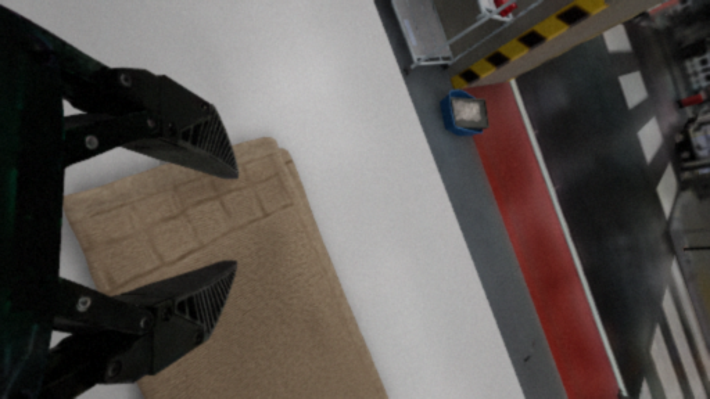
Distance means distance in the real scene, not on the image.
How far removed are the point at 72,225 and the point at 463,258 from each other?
0.417m

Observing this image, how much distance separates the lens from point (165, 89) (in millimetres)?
115

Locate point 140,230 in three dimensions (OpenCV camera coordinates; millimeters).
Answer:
(-150, 22, 212)

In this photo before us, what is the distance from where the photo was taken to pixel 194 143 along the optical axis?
0.444 feet

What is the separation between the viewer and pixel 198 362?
0.223 meters

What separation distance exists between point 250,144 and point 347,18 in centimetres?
23.6

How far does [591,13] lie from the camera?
1376 mm

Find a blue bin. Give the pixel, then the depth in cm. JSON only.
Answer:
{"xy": [445, 114], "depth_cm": 179.2}

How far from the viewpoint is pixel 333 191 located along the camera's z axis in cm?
32.7

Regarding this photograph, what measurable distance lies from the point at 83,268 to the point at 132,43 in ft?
0.578

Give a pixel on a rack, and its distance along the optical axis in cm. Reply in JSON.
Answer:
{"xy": [423, 22], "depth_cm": 176.8}

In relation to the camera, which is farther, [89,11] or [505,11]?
[505,11]

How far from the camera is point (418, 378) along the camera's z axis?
34.6cm

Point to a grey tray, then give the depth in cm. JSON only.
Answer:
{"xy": [481, 101], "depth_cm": 184.9}

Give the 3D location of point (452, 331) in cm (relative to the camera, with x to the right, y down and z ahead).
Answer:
(12.6, 17.1, 39.2)

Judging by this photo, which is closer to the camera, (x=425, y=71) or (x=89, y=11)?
(x=89, y=11)

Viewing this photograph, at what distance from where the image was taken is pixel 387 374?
1.062ft

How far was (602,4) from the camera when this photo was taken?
1.331 m

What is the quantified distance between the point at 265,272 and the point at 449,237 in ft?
0.876

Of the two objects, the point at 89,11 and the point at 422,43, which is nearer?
the point at 89,11
